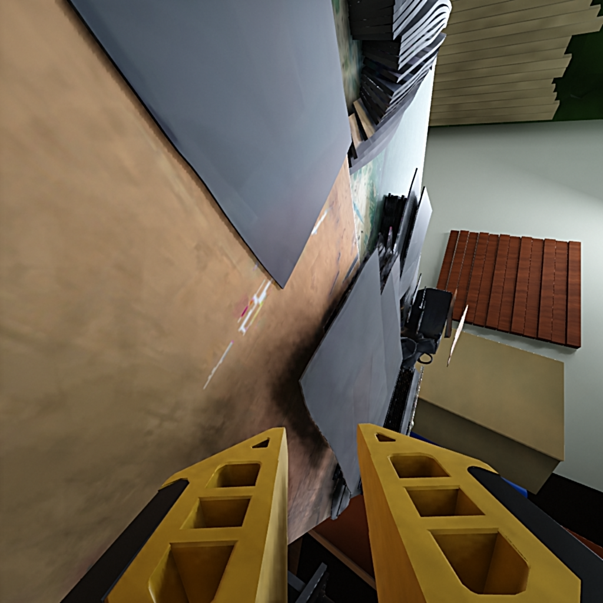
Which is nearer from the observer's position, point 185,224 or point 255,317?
point 185,224

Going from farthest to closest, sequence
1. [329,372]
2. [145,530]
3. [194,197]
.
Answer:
[329,372], [194,197], [145,530]

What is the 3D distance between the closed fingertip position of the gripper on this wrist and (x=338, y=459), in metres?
0.165

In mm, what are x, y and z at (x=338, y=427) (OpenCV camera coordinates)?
(29, 100, 210)

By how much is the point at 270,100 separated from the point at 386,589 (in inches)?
6.37

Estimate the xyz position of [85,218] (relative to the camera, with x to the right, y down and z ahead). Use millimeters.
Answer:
(-56, -21, 68)

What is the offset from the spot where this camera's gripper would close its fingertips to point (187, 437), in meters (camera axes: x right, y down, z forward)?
(-0.059, 0.017, 0.031)

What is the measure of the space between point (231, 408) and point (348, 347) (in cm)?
9.2

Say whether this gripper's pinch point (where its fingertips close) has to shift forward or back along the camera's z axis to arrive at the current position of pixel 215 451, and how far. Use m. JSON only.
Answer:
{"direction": "forward", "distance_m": 0.053}

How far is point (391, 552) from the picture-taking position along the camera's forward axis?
4.9 centimetres

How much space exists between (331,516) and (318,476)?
25.2 centimetres

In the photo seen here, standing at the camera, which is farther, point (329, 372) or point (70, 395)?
point (329, 372)

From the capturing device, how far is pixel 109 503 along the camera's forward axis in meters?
0.093

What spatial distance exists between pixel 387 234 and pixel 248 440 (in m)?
0.393

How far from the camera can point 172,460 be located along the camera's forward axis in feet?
0.379

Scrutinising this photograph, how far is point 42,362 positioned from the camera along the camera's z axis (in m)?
0.067

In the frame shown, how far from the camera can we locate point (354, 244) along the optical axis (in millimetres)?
277

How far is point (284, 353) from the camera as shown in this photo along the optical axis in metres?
0.189

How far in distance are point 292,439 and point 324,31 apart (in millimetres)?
292

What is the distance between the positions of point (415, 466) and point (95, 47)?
12.8 cm

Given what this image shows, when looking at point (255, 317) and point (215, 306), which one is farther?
point (255, 317)

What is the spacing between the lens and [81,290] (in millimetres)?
71

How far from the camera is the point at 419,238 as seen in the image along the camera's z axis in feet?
1.451

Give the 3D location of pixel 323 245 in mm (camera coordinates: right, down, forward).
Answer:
(17, -44, 206)

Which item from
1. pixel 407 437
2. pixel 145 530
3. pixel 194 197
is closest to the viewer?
pixel 145 530

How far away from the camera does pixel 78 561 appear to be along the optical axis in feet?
0.288

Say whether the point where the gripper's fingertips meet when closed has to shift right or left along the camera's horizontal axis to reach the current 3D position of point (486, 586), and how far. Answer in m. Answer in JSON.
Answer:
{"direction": "right", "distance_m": 0.025}
